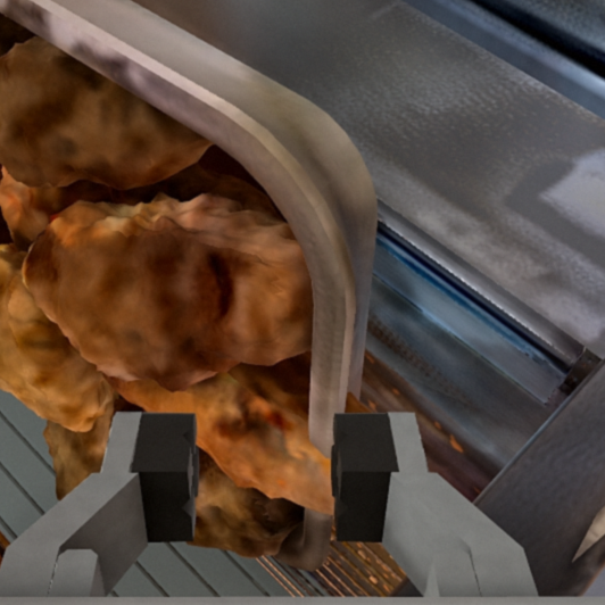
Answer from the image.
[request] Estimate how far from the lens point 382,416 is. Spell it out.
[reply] One hundred forty-four millimetres.
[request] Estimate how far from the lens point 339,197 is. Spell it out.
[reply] One hundred eighty-one millimetres.
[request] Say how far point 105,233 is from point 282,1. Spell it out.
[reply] Two hundred two millimetres.
